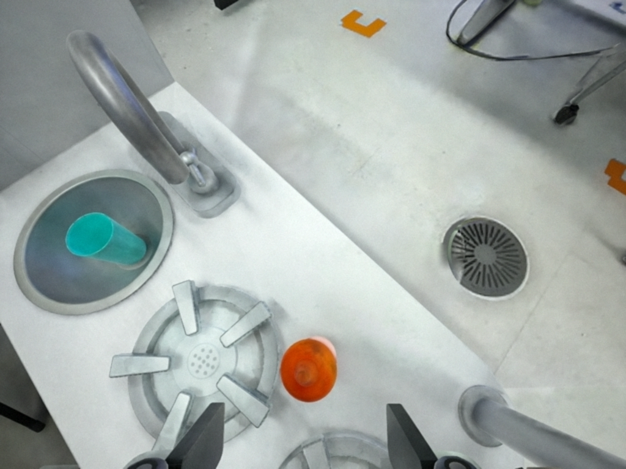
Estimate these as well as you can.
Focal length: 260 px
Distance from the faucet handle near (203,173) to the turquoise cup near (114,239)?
Best guess: 12.4cm.

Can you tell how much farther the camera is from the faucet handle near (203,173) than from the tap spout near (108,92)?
Roughly 11.1cm.

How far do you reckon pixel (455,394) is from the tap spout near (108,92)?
Straight line: 33.4cm.

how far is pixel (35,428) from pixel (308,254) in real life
Looks like 80.4cm.

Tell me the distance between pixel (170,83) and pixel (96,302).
That's roughly 29.0cm.

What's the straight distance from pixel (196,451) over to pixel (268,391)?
roughly 14.8cm

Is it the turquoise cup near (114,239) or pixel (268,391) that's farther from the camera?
The turquoise cup near (114,239) is further away.

